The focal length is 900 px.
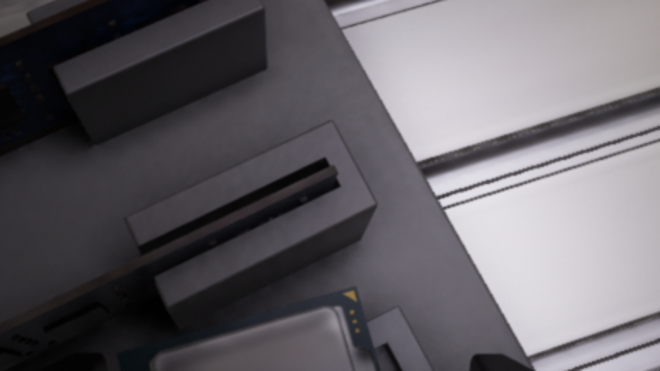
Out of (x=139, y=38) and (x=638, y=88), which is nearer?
(x=139, y=38)

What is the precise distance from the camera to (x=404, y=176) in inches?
6.22

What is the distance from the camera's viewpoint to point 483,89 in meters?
0.172

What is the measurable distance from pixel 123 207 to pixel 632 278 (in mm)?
91

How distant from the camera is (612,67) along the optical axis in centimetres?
17.6

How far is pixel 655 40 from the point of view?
178 mm

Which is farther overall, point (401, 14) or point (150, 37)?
point (401, 14)

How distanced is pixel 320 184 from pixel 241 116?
0.036 metres

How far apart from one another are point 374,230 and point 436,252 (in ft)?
0.037

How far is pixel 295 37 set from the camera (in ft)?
0.538

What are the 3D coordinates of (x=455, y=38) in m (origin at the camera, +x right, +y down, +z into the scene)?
(0.024, -0.028, 0.175)

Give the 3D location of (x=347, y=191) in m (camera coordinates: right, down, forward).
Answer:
(0.003, 0.001, 0.132)

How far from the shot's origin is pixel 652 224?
0.167 m

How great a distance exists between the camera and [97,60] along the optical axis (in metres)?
0.136

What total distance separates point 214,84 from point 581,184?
7.0 cm

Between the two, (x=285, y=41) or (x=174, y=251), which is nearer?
(x=174, y=251)

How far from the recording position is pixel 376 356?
0.448 ft
